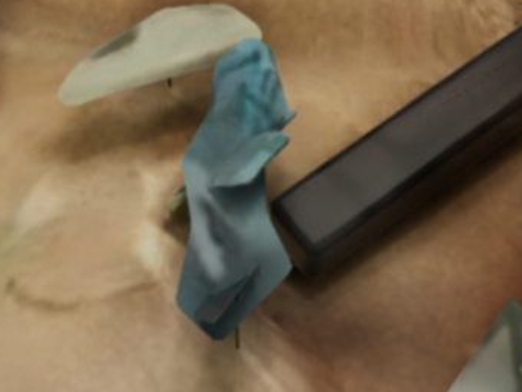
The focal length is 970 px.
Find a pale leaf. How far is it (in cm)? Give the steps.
Pixel: (200, 29)
Endpoints: (58, 96), (242, 13)
Apparent span = sqrt((242 - 58)^2 + (96 - 13)^2) = 202 px
Actual span: about 6.8 cm
Distance from the camera = focal length * actual span / apparent span = 970 * 6.8 / 202 = 32.7 cm
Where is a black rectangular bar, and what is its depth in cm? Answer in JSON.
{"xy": [380, 188], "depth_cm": 29.4}
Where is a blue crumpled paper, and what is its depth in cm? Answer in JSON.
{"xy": [215, 218], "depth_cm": 26.9}
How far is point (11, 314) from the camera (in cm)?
29.1
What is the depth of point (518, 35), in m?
0.326
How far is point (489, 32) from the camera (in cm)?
35.3
